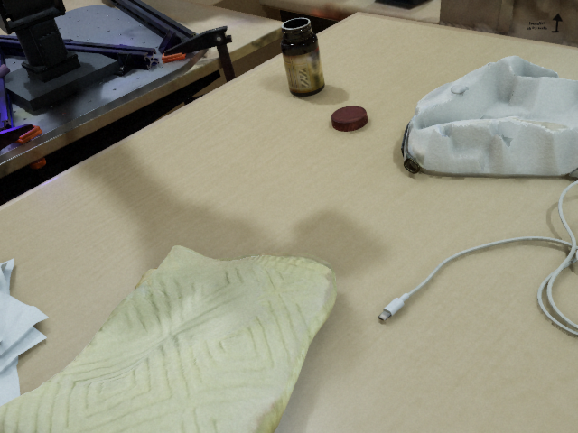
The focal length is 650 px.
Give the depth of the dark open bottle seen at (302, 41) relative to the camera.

Somewhere near 77 cm.

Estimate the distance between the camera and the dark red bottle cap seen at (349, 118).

Around 72 cm.

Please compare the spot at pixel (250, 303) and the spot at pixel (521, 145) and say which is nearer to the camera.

It's the spot at pixel (250, 303).

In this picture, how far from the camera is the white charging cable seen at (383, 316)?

The camera is 48 cm from the white charging cable seen at (383, 316).

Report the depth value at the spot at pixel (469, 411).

It's roughly 41 cm from the lens.

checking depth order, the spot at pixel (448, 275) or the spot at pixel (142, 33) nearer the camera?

Should be the spot at pixel (448, 275).

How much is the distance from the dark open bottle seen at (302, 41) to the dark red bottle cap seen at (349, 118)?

Around 12 cm.

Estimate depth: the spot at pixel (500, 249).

It's 52 cm away.

